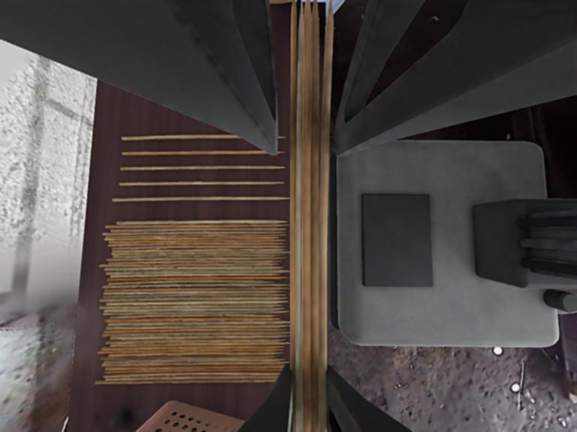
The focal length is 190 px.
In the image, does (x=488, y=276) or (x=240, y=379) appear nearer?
(x=240, y=379)

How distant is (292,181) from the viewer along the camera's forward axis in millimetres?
87

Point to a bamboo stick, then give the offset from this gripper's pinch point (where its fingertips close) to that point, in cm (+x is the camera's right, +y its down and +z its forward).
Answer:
(247, 326), offset (-6.0, 6.3, 15.1)

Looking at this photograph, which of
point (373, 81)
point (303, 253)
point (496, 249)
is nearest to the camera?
point (373, 81)

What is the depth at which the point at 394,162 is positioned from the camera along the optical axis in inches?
16.84

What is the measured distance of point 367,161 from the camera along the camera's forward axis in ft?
1.404

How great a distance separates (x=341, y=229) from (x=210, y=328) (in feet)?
1.046

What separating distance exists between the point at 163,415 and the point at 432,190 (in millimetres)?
576

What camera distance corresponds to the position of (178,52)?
18 mm

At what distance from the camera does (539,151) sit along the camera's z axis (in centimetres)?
43.1

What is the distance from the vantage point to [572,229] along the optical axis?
0.915ft

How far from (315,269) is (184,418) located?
0.281 metres

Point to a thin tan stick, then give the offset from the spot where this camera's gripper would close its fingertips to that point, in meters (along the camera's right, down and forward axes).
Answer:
(299, 128), offset (-0.004, -0.117, -0.002)

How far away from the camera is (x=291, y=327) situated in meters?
0.083

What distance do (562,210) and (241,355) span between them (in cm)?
57.6

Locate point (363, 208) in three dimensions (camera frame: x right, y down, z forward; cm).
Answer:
(16.1, -1.7, 41.4)

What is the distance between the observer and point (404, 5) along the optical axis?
0.159 feet

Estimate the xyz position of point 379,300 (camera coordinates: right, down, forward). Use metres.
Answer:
(0.193, 0.179, 0.406)

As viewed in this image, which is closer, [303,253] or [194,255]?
[303,253]
